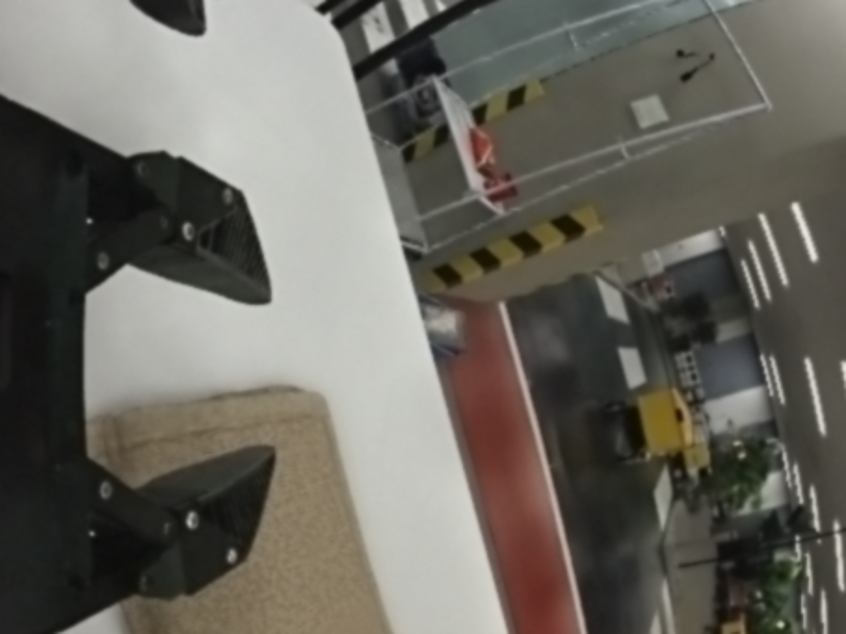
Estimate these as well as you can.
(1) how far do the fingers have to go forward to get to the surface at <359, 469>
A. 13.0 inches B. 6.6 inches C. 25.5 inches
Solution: B.
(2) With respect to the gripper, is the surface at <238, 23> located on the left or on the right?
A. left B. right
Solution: A.
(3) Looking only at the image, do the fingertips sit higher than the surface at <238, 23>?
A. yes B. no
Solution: B.
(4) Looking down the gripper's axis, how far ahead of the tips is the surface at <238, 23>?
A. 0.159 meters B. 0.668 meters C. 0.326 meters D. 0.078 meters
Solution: A.
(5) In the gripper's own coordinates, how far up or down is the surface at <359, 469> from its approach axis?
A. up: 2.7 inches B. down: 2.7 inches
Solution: B.
